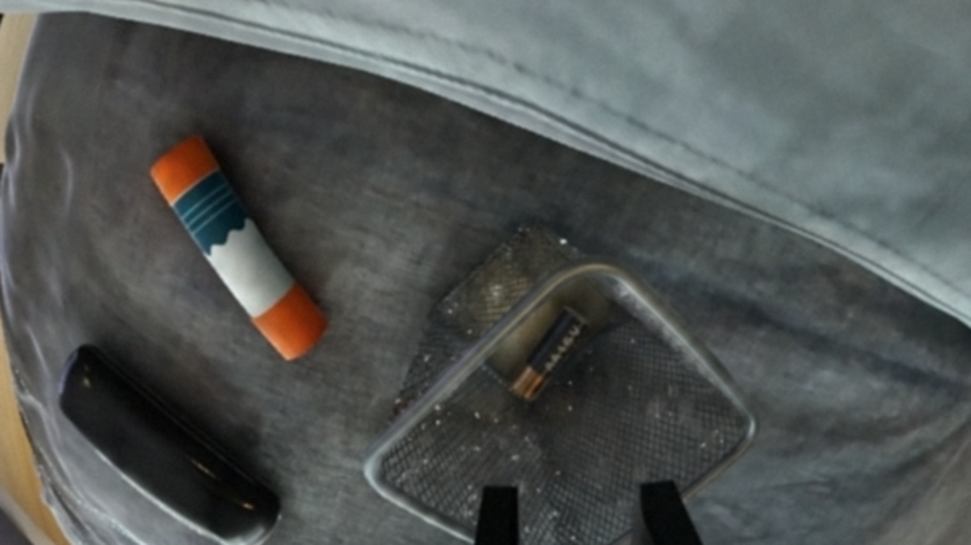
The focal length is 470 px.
Where does the black glasses case at (237, 497) lie vertically with respect to the gripper's line of approach, according to the wrist camera in inches? Round it. Number only. Use signs: + is up. -4
How far across, left or right, is the black glasses case at (237, 497) from the jaws in inches? Round it. Number only. Count right as positive. -7
What is the lateral distance, with direction, from the gripper tips to the glue stick at (233, 241) in inches? Round it. Number only. Count right as positive. -5
To point the jaws dead-on at the spot at pixel (258, 305), how much should they move horizontally and vertically in the end effector's frame in inches? Round it. Number only. Positive means right and up. (-5, 1)
How far is the mesh stationery holder at (505, 334) from my fingertips in inches? Round it. Number only. 2
What direction, left or right, puts the gripper in line with the spot at pixel (234, 505)? left
Quick sanity check: is the small battery closer than 2 inches to the end effector tips? Write 1 for yes and 0 for no. 0
